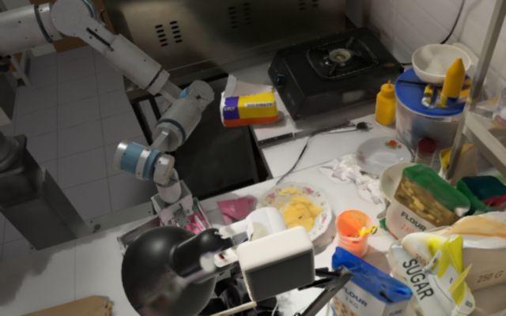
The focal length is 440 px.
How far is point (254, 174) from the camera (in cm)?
192.5
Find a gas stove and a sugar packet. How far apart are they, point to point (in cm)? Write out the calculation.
Gas stove: pixel (292, 81), depth ~ 141.3 cm
Sugar packet: pixel (449, 257), depth ~ 77.1 cm
Difference across the image ~ 47.4 cm
Depth difference = 141.3 - 77.1 = 64.2 cm
Distance = sqrt(difference across the image**2 + depth difference**2) = sqrt(47.4**2 + 64.2**2) = 79.8 cm
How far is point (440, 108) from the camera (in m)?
1.12
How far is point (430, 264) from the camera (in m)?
0.83
